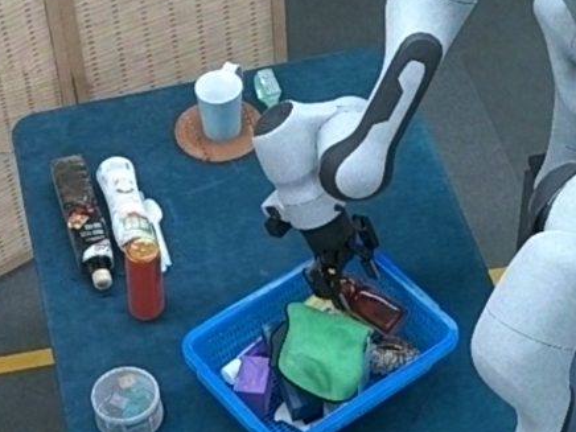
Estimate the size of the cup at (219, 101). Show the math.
Physical span: about 12.2 cm
Edges: (219, 70), (219, 141)
Apparent span = 141 - 70 = 71 px
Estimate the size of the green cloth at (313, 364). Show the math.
Physical span: about 12.9 cm
Edges: (305, 392), (329, 313)
Apparent span = sqrt((329 - 305)^2 + (392 - 313)^2) = 83 px
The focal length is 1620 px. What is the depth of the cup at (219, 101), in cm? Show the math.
Distance from the camera = focal length * physical span / apparent span = 1620 * 12.2 / 71 = 278.4 cm
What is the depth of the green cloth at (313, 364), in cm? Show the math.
Distance from the camera = focal length * physical span / apparent span = 1620 * 12.9 / 83 = 251.8 cm
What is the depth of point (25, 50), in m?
3.269
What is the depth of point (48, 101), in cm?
339.5
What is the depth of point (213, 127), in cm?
281.6
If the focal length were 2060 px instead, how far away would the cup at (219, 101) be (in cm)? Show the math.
Distance from the camera = focal length * physical span / apparent span = 2060 * 12.2 / 71 = 354.0 cm
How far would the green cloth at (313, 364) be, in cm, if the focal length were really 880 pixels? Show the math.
Distance from the camera = focal length * physical span / apparent span = 880 * 12.9 / 83 = 136.8 cm
